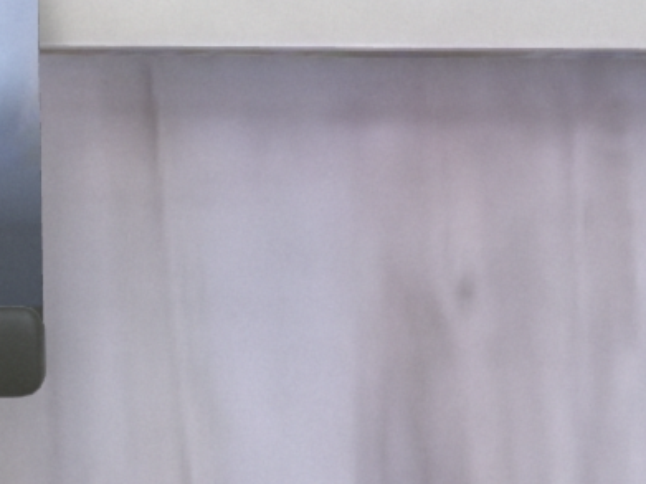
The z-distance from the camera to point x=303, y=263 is 230 mm.
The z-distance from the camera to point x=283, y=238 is 229 mm.
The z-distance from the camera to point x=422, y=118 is 228 mm.
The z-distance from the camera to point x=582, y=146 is 231 mm.
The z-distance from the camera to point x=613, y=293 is 234 mm.
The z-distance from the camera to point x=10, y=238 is 197 mm.
